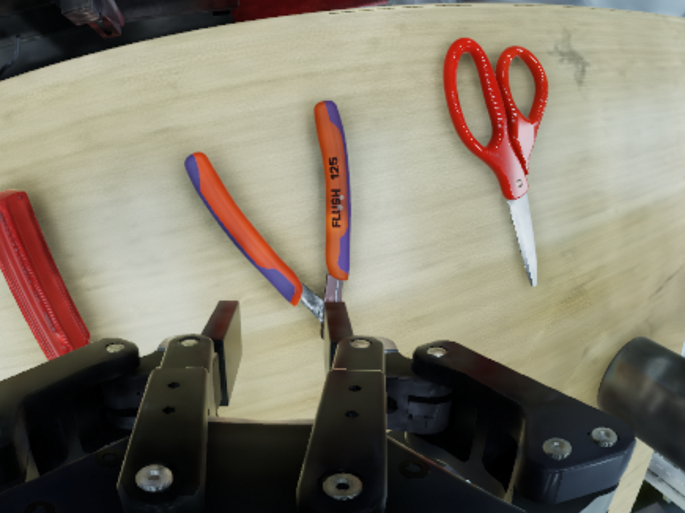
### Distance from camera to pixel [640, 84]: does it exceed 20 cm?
yes

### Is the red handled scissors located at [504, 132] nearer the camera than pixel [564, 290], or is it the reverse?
red handled scissors located at [504, 132]

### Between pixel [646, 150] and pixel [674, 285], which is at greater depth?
pixel [674, 285]

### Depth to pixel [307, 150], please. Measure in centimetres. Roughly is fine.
21

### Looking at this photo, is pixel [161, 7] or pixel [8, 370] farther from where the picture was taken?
pixel [161, 7]

